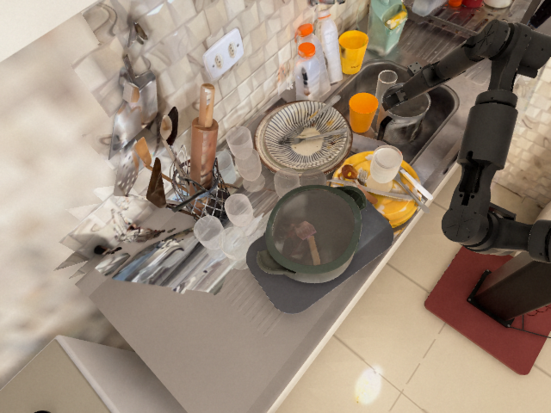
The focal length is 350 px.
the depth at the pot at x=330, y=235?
70.9 cm
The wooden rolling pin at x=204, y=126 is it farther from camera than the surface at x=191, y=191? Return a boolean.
false
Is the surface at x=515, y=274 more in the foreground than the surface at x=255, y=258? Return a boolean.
false
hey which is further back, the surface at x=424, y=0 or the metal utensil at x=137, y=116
the surface at x=424, y=0
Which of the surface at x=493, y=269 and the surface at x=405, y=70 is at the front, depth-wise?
the surface at x=405, y=70
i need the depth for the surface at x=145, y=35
64.4 cm
